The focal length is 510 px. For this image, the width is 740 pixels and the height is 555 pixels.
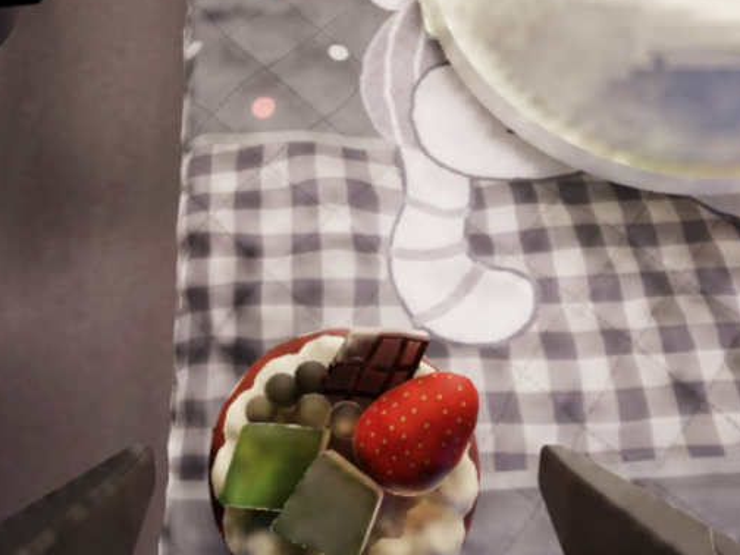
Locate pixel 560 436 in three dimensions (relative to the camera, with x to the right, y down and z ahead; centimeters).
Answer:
(6.0, 5.1, 16.7)

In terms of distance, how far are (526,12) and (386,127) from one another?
63mm

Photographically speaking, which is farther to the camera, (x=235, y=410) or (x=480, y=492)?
(x=480, y=492)

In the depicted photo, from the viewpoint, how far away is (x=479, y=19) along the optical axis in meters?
0.198

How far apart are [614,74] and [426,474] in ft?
0.484

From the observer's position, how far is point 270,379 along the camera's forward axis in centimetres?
10.8

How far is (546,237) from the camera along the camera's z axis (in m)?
0.187

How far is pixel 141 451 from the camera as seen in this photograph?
10.4 centimetres

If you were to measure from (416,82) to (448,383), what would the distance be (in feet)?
0.512

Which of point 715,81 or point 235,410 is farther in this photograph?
point 715,81

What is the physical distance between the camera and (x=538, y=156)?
0.202 metres

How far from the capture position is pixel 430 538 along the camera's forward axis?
0.339 ft

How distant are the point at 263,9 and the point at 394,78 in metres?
0.069

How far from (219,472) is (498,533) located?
9.4 centimetres

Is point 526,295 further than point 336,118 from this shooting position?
No

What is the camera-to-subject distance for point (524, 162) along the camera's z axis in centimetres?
20.2

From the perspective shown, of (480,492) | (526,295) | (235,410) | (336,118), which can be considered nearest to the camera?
(235,410)

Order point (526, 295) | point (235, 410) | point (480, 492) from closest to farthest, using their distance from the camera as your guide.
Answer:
point (235, 410) < point (480, 492) < point (526, 295)

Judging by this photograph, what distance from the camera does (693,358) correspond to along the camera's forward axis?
0.583 ft

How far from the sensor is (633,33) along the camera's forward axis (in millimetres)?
165

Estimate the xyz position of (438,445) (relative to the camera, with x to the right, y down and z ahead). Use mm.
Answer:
(12, 31, 95)

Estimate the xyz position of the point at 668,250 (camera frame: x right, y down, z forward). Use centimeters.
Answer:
(10.8, -1.0, 19.2)

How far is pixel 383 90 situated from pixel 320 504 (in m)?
0.166
